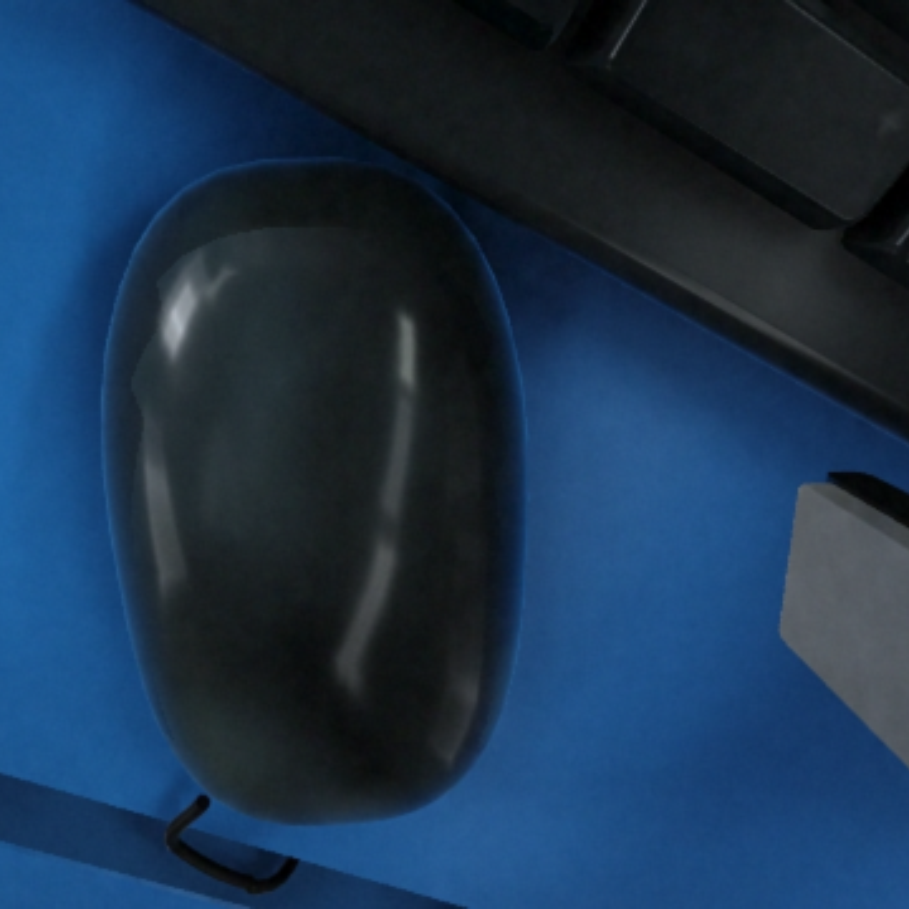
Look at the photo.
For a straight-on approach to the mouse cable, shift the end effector 1.3 inches to the left and 3.7 inches down.
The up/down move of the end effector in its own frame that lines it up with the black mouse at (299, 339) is 0.9 inches up.
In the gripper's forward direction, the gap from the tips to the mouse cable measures 2.7 inches.
